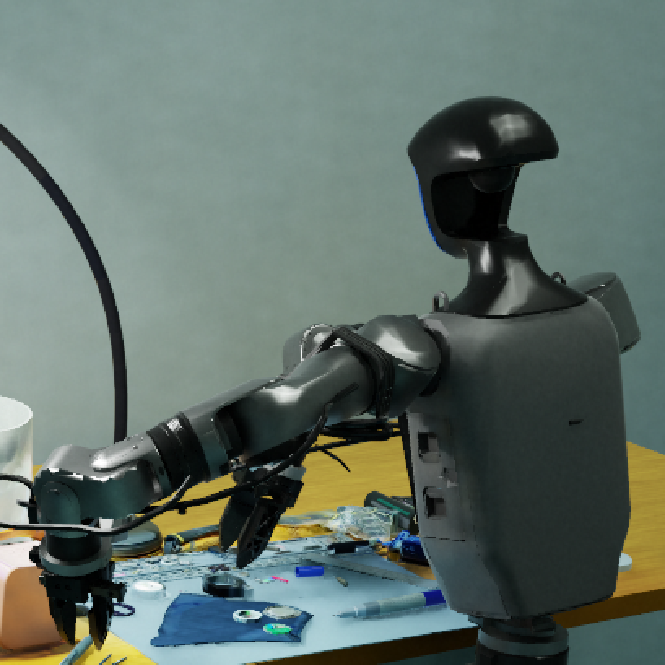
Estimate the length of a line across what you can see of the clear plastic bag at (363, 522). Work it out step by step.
True size ~ 8.0 cm
Edge pixels: (326, 519), (398, 526)
Apparent size = sqrt((398 - 326)**2 + (526 - 519)**2) = 72 px
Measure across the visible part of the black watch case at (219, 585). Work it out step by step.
True size ~ 4.2 cm
Edge pixels: (201, 585), (243, 585)
Apparent size = 243 - 201 = 42 px
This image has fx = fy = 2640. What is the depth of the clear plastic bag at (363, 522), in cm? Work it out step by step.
Depth = focal length * true size / apparent size = 2640 * 8.0 / 72 = 293.3 cm
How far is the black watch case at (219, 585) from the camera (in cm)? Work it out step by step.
Depth = focal length * true size / apparent size = 2640 * 4.2 / 42 = 264.0 cm
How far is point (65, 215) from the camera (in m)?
2.654
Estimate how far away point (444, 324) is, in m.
2.423
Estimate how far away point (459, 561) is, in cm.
245.2
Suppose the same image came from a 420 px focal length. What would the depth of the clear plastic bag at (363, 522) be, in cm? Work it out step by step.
Depth = focal length * true size / apparent size = 420 * 8.0 / 72 = 46.7 cm
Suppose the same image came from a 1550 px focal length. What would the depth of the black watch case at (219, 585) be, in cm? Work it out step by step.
Depth = focal length * true size / apparent size = 1550 * 4.2 / 42 = 155.0 cm
